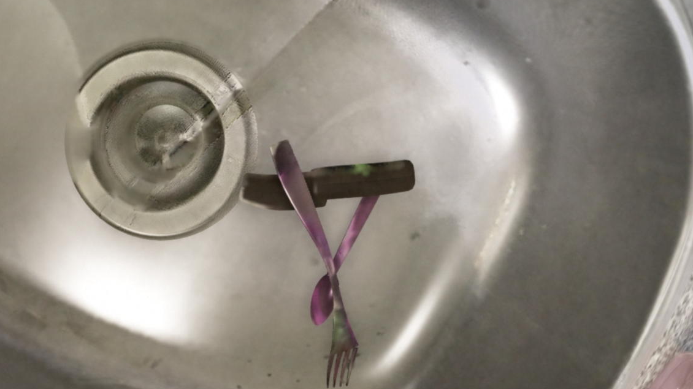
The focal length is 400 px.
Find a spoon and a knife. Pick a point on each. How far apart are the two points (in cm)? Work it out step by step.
Spoon: at (361, 210), depth: about 26.0 cm
Knife: at (351, 182), depth: about 24.6 cm
Gap in the image plane: about 2.0 cm
Depth gap = 26.0 - 24.6 = 1.4 cm
Total distance = sqrt(gap in the image plane^2 + depth gap^2) = sqrt(2.0^2 + 1.4^2) = 2.4 cm
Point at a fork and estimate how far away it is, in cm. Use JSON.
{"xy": [291, 172], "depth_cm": 23.7}
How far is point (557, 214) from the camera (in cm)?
23.1
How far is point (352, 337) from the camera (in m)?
0.273
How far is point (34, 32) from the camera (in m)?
0.199
